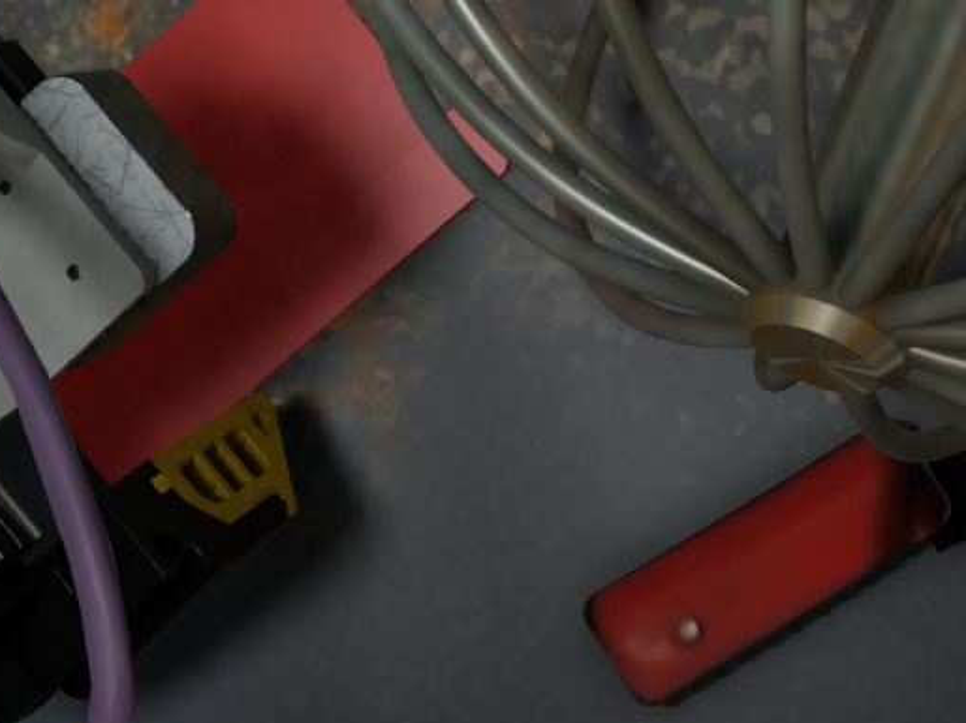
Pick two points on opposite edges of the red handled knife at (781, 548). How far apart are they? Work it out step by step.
Physical span ~ 2.6 cm
Opposite edges: (754, 497), (815, 610)
Span in the image = sqrt((815 - 754)**2 + (610 - 497)**2) = 128 px
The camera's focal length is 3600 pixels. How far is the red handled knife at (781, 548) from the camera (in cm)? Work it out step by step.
Distance from the camera = focal length * physical span / span in the image = 3600 * 2.6 / 128 = 73.1 cm
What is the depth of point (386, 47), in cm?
66.7
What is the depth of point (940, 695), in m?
0.75
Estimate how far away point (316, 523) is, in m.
0.78
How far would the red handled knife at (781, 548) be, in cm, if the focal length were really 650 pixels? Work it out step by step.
Distance from the camera = focal length * physical span / span in the image = 650 * 2.6 / 128 = 13.2 cm
